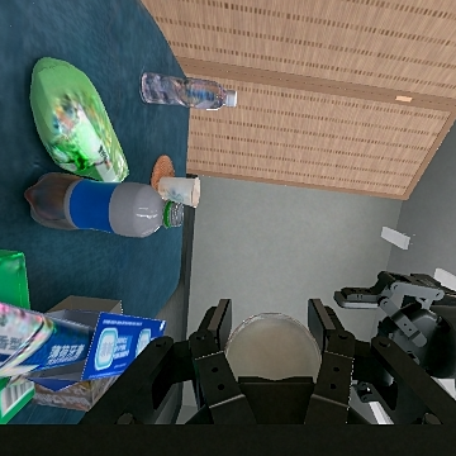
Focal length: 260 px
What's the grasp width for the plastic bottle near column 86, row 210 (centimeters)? Best guess: 5.1 cm.
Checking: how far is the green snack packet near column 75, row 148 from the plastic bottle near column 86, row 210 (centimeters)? Best guess: 6.9 cm.
